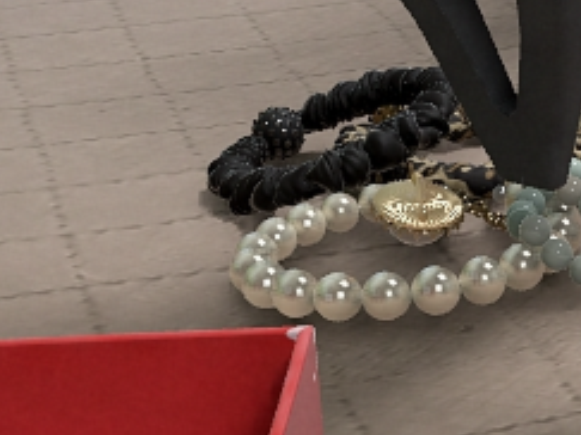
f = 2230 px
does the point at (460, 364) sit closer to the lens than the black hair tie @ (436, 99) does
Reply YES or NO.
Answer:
YES
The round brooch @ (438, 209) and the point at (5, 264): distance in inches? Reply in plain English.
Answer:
roughly 3.6 inches
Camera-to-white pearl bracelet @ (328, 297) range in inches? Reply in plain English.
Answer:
Looks like 16.3 inches.
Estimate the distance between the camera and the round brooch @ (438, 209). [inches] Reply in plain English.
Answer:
The camera is 17.7 inches from the round brooch @ (438, 209).
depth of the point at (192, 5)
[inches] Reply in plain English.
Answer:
I'd estimate 26.1 inches.
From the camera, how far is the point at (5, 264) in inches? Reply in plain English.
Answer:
About 18.6 inches from the camera.
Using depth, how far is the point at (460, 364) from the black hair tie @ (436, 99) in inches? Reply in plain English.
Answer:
They're about 4.3 inches apart.
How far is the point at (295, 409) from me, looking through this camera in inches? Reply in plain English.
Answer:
11.3 inches, roughly.
